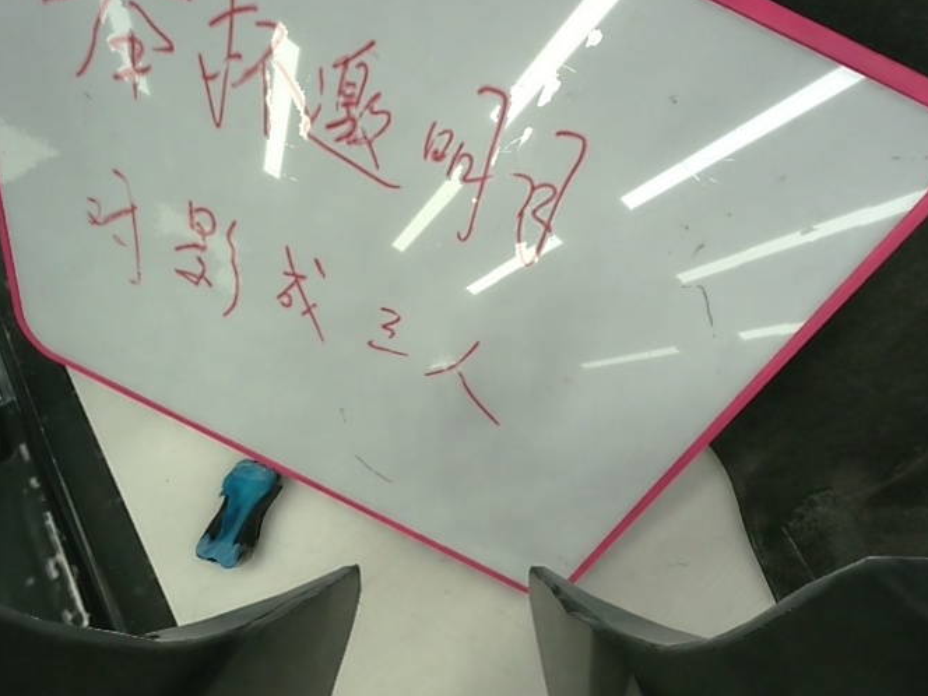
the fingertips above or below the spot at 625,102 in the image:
Below
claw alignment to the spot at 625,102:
Right 6.8 centimeters, up 14.2 centimeters
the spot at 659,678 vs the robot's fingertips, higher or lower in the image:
Lower
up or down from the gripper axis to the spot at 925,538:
Down
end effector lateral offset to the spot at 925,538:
Right 26.2 centimeters
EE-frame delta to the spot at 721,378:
Right 12.8 centimeters, up 3.7 centimeters, forward 7.0 centimeters
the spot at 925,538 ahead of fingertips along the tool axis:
5.7 centimeters
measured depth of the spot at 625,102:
13.7 centimeters
